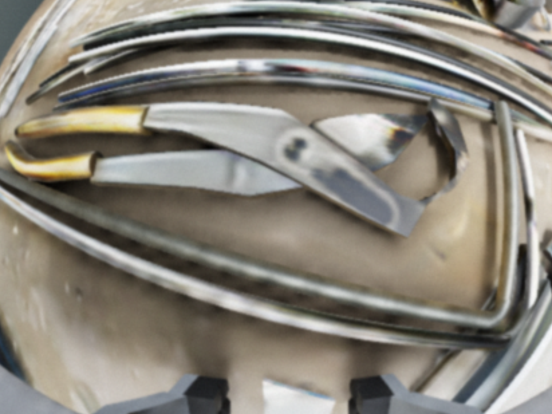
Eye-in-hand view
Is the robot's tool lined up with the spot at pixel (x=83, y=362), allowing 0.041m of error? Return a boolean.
false
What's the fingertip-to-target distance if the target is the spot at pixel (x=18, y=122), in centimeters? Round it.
approx. 23cm
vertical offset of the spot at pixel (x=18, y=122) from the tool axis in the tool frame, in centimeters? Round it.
up by 13cm
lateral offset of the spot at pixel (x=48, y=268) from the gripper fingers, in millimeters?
left by 117mm
